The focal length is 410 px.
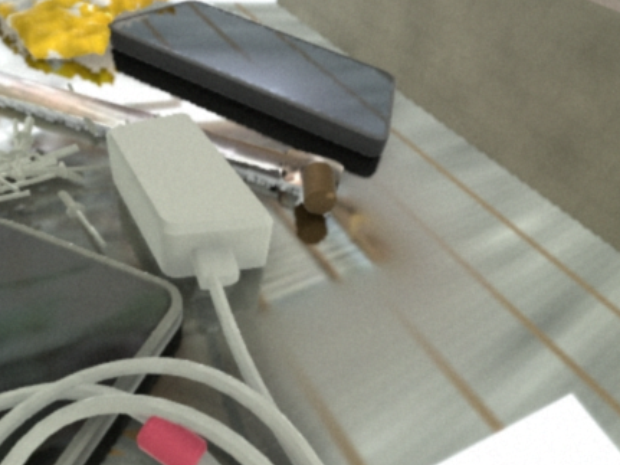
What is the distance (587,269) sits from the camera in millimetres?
184

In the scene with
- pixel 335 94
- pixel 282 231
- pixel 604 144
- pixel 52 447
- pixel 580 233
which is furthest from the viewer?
pixel 604 144

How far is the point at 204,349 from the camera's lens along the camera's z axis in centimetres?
12.3

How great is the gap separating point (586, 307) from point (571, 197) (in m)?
0.083

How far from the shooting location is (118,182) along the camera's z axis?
15.2cm

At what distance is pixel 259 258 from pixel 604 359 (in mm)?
129

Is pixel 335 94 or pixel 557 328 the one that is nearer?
pixel 557 328

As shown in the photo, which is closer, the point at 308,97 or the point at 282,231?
the point at 282,231

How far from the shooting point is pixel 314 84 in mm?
233

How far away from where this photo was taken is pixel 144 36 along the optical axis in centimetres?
23.4

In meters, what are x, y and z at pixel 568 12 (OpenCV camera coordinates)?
(0.374, -0.318, 0.593)

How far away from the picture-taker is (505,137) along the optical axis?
262mm

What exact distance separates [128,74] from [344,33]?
188 mm

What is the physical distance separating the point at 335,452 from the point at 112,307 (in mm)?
72

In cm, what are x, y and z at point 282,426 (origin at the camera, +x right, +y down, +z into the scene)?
(-0.6, 4.1, 8.8)

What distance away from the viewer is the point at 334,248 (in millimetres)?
162

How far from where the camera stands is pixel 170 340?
0.122 metres
